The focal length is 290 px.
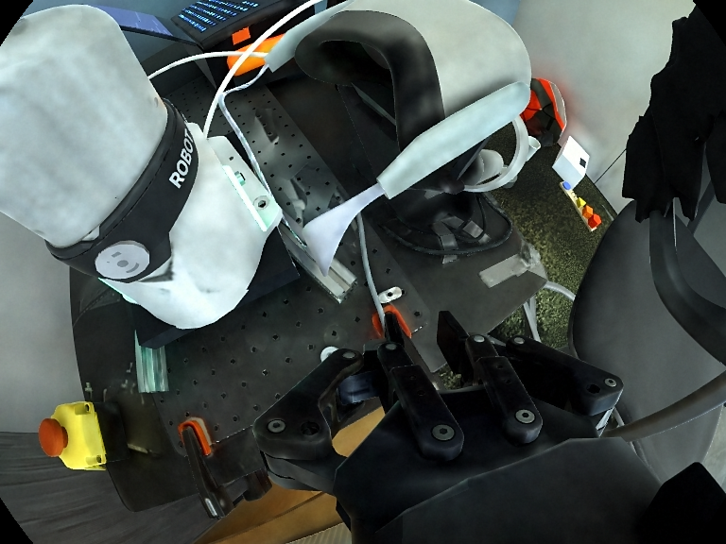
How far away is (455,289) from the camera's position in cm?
29.5

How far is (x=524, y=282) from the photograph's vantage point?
296 mm

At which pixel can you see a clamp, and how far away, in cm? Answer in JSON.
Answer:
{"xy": [208, 490], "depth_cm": 18.7}

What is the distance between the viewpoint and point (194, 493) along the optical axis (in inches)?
8.52

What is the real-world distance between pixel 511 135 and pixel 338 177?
152.9 cm

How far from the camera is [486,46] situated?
126 millimetres

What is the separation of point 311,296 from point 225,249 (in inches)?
4.09

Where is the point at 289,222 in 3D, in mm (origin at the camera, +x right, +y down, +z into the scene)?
(-73, -49, 283)

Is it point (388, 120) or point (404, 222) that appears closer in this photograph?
point (388, 120)

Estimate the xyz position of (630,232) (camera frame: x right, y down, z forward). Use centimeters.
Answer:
(43.2, -6.3, 33.3)

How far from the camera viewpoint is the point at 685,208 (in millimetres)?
141

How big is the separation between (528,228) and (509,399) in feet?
4.39

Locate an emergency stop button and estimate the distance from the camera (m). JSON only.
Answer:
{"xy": [91, 444], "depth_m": 0.174}

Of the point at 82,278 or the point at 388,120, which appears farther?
the point at 82,278

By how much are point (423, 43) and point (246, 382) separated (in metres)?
0.31

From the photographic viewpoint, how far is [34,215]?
0.07 meters

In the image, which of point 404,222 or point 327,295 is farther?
point 404,222

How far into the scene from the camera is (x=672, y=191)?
0.512 ft

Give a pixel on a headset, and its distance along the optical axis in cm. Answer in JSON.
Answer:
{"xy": [445, 44], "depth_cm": 13.3}

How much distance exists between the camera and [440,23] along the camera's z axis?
13.5 cm
